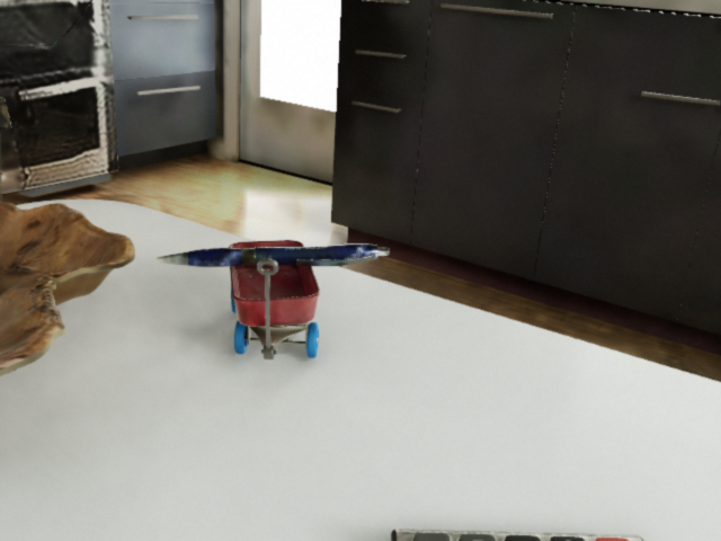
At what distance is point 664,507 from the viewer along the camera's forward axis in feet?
1.153

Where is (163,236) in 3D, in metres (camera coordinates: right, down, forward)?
(-0.163, -0.028, 0.648)

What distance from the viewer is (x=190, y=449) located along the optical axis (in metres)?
0.377

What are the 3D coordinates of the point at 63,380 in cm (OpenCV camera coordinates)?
(-16.3, 6.0, 43.0)

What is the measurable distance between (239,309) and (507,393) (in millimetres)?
157

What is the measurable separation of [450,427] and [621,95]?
70.39 inches

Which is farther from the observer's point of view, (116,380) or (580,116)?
(580,116)

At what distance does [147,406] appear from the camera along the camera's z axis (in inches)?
16.13

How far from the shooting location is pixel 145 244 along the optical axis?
0.630 metres

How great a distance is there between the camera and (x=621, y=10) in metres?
1.941

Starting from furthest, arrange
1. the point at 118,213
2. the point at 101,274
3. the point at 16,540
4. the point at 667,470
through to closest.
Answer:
the point at 118,213 → the point at 101,274 → the point at 667,470 → the point at 16,540

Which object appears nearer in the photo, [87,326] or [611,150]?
[87,326]

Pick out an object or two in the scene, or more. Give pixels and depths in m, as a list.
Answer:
- red toy wagon (278, 295): 0.483 m
- blue pen (326, 257): 0.484 m

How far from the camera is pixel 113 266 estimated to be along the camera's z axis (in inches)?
18.26

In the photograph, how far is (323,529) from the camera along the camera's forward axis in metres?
0.329

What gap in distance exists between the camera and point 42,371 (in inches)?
17.24

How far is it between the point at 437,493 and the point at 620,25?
1.853m

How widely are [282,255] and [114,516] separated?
19.5cm
